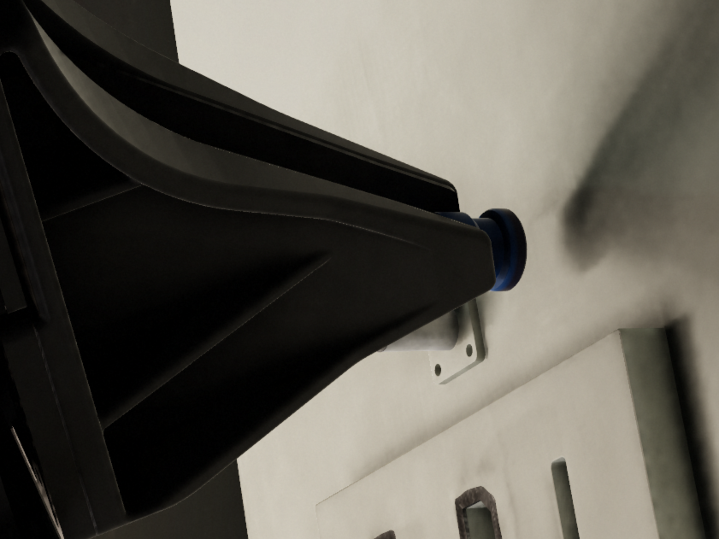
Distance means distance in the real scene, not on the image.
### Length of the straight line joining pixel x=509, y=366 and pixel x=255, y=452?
I'd say 0.109 m.

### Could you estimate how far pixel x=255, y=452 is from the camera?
Its depth is about 0.572 m.

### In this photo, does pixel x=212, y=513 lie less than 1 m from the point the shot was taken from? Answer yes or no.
Yes.

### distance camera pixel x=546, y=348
Around 0.466 m.

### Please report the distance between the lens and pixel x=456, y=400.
About 0.495 m from the camera.

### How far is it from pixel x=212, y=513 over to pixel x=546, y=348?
The distance is about 0.162 m.

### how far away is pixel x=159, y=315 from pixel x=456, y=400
About 0.093 m, straight-line.

